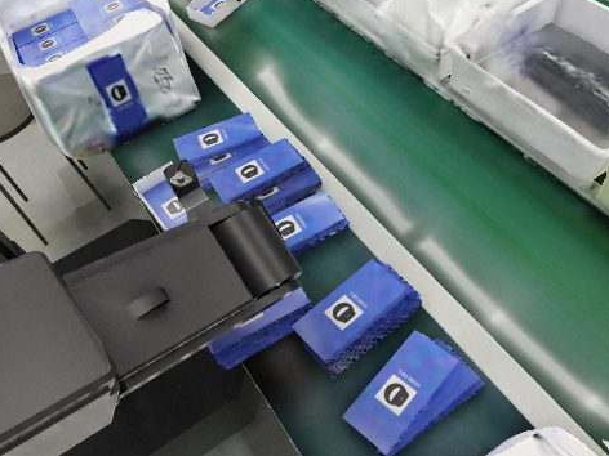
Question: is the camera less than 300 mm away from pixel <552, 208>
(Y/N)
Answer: N

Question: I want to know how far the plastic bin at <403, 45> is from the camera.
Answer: About 913 mm

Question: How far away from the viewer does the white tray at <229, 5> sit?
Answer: About 1067 mm

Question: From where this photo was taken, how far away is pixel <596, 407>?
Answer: About 568 mm

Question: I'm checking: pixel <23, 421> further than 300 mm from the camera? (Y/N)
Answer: N

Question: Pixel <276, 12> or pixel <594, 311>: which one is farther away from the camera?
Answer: Pixel <276, 12>

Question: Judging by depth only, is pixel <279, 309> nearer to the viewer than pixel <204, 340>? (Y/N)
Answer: N

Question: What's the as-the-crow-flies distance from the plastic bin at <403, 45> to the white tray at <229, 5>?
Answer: About 388 mm

